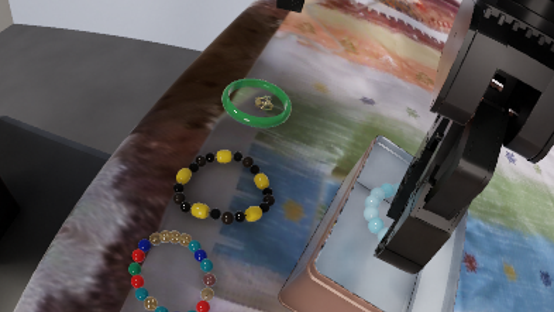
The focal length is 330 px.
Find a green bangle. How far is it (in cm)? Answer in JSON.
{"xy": [236, 116], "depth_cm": 32.9}
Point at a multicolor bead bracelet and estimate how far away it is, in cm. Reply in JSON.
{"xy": [182, 239], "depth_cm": 22.5}
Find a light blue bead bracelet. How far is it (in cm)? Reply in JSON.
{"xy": [368, 213], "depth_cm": 24.3}
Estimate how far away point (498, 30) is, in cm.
9.4
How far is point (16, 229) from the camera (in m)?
0.47
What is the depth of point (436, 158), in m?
0.15
